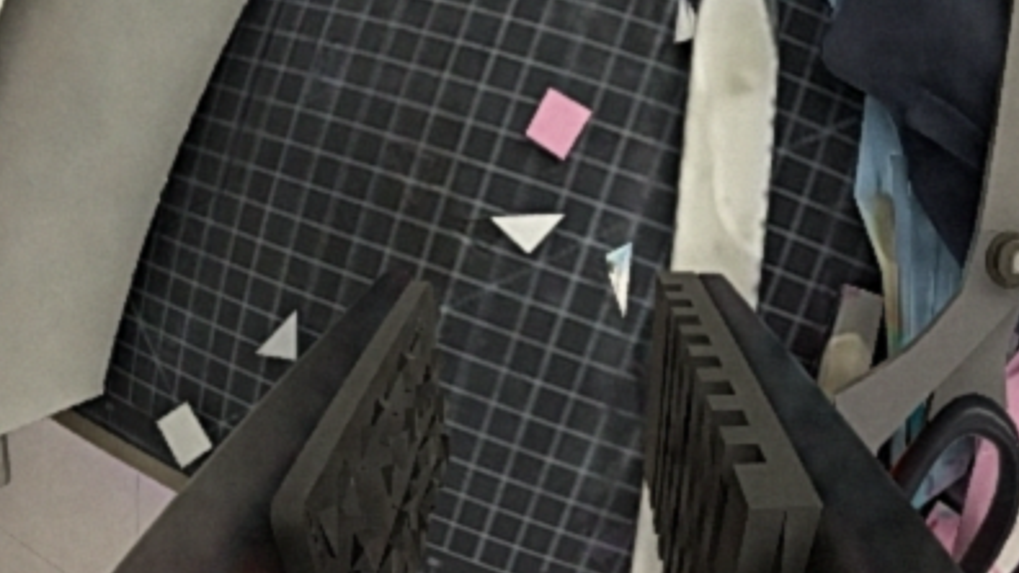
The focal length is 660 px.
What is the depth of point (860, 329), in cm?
16.0
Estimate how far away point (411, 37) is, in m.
0.17
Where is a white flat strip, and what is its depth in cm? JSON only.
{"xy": [705, 202], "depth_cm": 16.0}
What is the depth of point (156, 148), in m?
0.16
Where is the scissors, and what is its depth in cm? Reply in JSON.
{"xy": [1015, 169], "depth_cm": 12.0}
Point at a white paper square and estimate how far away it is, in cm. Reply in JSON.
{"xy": [187, 440], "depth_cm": 18.7}
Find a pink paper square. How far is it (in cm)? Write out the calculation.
Location: (561, 112)
Opposite edges: (544, 144), (570, 100)
Span in the image = √((570 - 544)² + (144 - 100)²) = 51 px
Physical span ≈ 1.3 cm
Depth = focal length · physical span / span in the image = 660 · 1.3 / 51 = 16.8 cm
